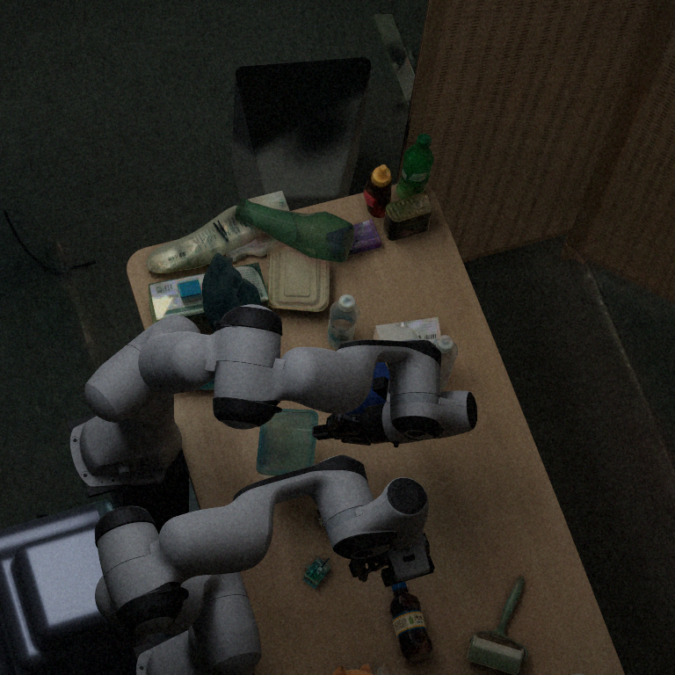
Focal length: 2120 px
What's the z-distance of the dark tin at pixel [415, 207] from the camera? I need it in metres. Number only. 4.49
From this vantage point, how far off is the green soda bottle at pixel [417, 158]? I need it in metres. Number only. 4.44
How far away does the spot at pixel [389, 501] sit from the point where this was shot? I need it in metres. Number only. 3.58
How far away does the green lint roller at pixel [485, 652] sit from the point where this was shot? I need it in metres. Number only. 4.08
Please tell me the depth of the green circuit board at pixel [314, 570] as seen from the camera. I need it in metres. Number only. 4.17
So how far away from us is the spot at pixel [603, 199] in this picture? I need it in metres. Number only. 5.14
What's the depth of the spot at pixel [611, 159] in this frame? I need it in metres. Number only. 4.99
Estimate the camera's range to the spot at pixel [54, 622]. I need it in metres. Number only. 4.07
